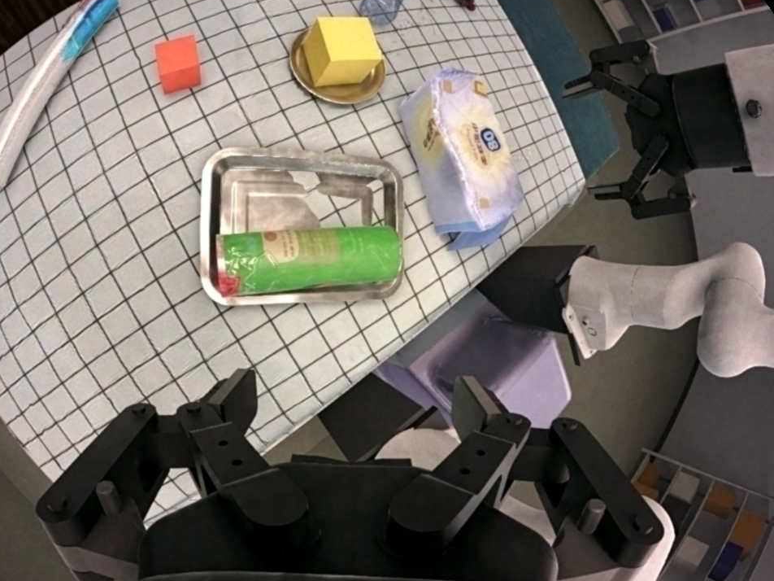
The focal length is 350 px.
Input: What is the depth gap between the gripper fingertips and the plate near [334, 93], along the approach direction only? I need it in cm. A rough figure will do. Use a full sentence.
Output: The plate near [334, 93] lies ahead of the gripper tips, along the gripper axis, by 31 cm.
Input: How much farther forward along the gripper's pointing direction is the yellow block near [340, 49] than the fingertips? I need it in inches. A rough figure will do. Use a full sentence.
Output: The remaining forward travel before the fingers are even with the yellow block near [340, 49] is 10 in.
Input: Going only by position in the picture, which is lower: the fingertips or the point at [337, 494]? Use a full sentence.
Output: The point at [337, 494] is lower in the picture.
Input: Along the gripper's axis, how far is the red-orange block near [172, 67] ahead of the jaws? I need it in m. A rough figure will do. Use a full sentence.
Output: The remaining forward travel before the fingers are even with the red-orange block near [172, 67] is 0.19 m.
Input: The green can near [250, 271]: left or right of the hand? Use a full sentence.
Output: Aligning the TCP with the green can near [250, 271] requires a shift to the left.
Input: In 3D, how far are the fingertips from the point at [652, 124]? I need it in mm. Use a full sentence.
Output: The gap from the gripper tips to the point at [652, 124] is around 287 mm.
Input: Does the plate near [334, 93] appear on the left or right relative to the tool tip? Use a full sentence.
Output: The lateral correction needed for the plate near [334, 93] is to the left.
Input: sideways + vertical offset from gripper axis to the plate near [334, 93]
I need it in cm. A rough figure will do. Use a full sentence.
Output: Aligning the claw with the plate near [334, 93] in the gripper's frame takes 3 cm left and 26 cm up.
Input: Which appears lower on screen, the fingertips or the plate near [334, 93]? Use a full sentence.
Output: The fingertips are lower in the shot.
